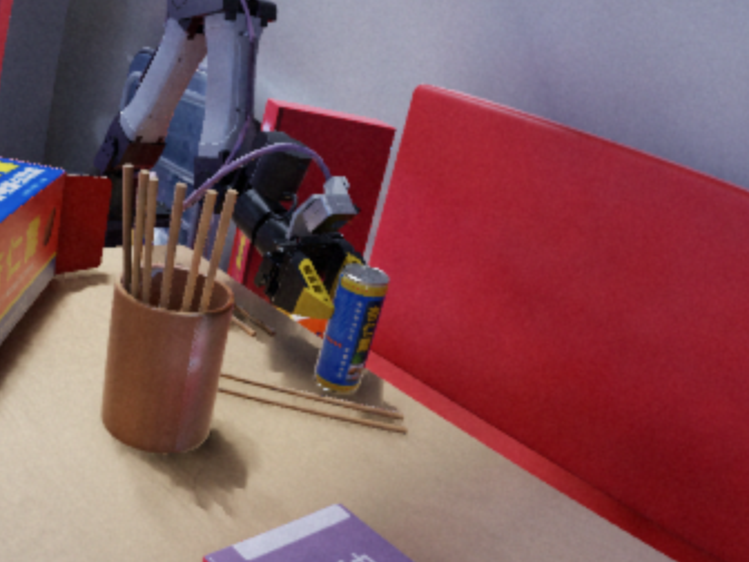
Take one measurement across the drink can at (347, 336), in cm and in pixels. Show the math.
Actual size ≈ 13.9 cm
Edges: (332, 392), (368, 265)
Size in pixels = sqrt((368 - 332)^2 + (392 - 265)^2) = 132 px
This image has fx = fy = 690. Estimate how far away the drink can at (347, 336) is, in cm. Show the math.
Depth = focal length * actual size / size in pixels = 690 * 13.9 / 132 = 72.7 cm
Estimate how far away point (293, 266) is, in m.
0.699
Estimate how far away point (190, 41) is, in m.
0.873
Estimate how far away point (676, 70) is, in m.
1.188
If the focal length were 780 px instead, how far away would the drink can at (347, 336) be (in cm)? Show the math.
Depth = focal length * actual size / size in pixels = 780 * 13.9 / 132 = 82.1 cm
